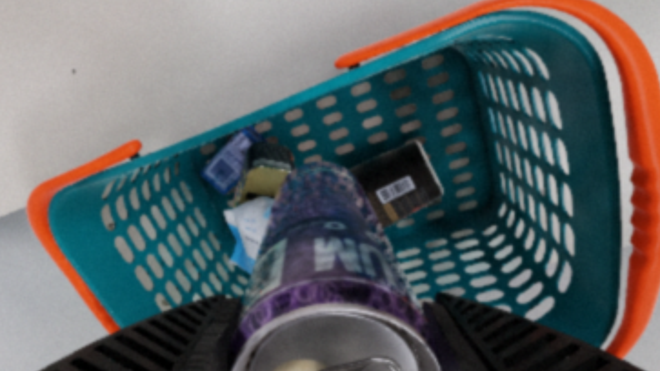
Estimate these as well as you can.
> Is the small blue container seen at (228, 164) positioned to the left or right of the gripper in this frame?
Left
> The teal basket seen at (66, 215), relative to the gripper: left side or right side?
Left
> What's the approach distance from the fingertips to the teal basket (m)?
Approx. 0.149 metres
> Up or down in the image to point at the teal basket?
Up
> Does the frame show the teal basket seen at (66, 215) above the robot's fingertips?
Yes
